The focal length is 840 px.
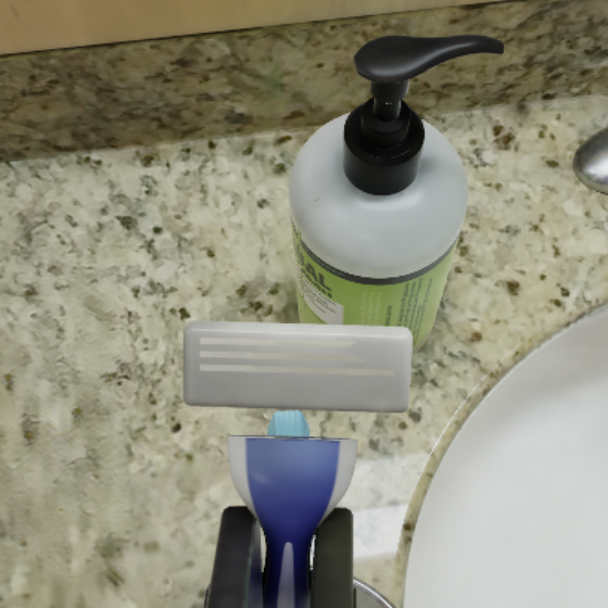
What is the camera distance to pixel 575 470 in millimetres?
528

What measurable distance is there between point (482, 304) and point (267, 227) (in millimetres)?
116

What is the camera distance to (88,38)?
38.1cm

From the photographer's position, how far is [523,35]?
0.414 meters

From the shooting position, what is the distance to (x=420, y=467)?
0.381m

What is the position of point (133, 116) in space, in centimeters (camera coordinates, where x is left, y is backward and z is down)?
(8.7, -43.6, -9.5)

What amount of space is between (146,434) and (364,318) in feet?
0.404

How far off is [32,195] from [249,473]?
34.3cm

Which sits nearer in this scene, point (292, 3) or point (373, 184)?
point (373, 184)

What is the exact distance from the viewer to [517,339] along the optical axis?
406 mm

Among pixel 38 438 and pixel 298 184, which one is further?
pixel 38 438

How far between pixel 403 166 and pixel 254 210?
17.1 centimetres

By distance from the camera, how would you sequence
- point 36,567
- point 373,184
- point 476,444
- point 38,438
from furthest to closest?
point 476,444, point 38,438, point 36,567, point 373,184

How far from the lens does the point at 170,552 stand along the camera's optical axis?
0.369 m

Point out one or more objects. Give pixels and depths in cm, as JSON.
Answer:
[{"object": "blue razor", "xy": [342, 367], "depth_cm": 13.9}]

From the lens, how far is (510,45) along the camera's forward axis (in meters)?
0.420

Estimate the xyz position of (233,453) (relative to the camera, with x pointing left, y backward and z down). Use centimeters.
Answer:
(1.2, -14.4, 2.6)

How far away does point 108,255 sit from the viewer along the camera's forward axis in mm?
432
